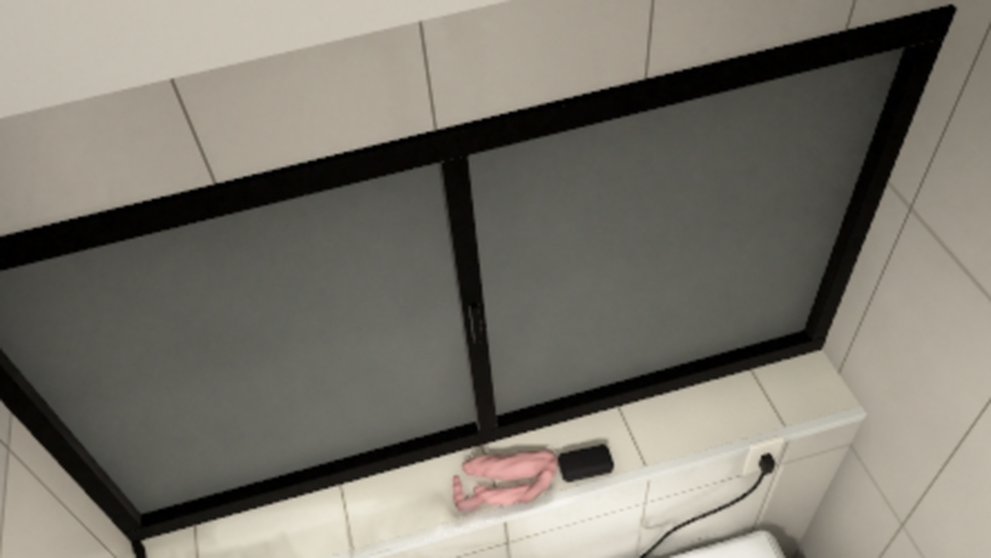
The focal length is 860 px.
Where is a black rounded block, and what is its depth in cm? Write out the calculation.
Pixel: (601, 454)
Endpoints: (559, 468), (611, 458)
Size in the image = sqrt((611 - 559)^2 + (468 - 458)^2) = 53 px
Actual size: about 10.8 cm
Distance = focal length * actual size / size in the image = 860 * 10.8 / 53 = 175.2 cm
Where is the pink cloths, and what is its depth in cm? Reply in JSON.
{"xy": [483, 469], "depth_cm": 177.8}
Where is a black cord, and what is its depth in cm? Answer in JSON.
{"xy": [766, 465], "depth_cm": 180.1}
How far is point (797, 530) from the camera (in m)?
2.241
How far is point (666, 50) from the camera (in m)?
1.201
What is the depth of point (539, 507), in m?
1.749
